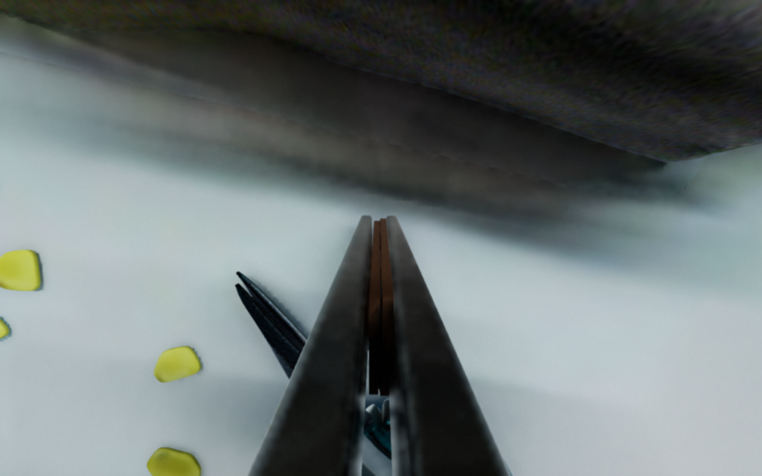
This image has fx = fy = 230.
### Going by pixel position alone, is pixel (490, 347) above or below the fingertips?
below

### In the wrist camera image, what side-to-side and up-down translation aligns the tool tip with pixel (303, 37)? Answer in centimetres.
left by 2, up by 7

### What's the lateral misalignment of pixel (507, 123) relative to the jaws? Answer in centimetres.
right by 5

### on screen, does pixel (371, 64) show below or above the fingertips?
above

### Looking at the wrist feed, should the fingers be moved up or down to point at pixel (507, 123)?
up

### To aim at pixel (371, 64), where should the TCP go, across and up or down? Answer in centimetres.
left by 0, up by 6

